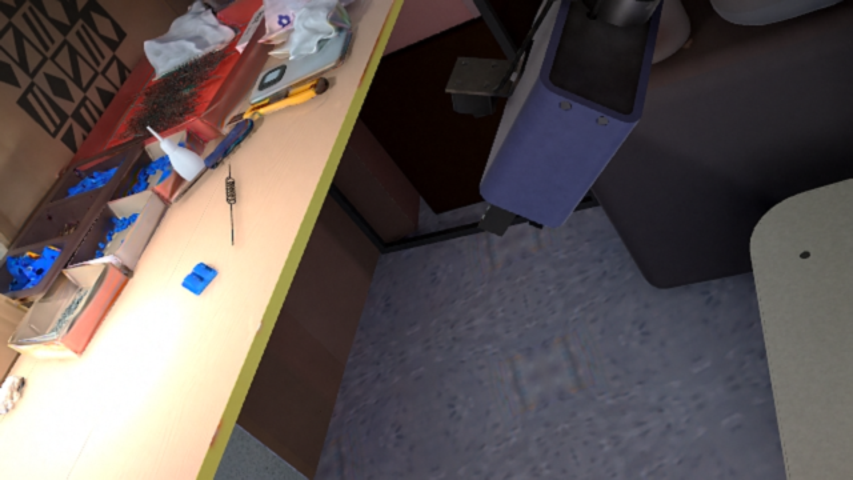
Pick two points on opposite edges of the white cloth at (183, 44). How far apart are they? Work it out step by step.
Actual size ≈ 14.2 cm
Opposite edges: (154, 68), (217, 18)
Apparent size = √((217 − 154)² + (68 − 18)²) = 80 px
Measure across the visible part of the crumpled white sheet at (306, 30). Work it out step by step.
Actual size ≈ 5.8 cm
Opposite edges: (296, 16), (320, 49)
Apparent size = √((320 − 296)² + (49 − 16)²) = 41 px
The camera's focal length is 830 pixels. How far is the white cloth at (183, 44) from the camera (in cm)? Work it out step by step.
Depth = focal length × actual size ÷ apparent size = 830 × 14.2 ÷ 80 = 147.3 cm
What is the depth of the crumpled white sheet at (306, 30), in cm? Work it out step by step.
Depth = focal length × actual size ÷ apparent size = 830 × 5.8 ÷ 41 = 117.4 cm
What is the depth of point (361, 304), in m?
1.960
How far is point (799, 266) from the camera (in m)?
1.027
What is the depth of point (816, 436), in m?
0.881
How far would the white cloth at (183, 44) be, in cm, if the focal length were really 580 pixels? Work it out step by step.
Depth = focal length × actual size ÷ apparent size = 580 × 14.2 ÷ 80 = 103.0 cm
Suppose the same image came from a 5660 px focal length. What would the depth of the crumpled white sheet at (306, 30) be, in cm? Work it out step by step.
Depth = focal length × actual size ÷ apparent size = 5660 × 5.8 ÷ 41 = 800.7 cm
